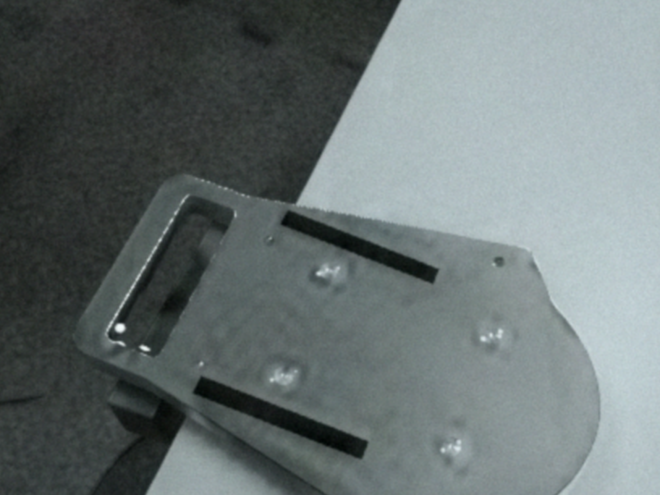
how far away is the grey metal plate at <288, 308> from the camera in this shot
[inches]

20.3

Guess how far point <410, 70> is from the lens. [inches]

24.7

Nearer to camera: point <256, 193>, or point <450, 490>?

point <450, 490>

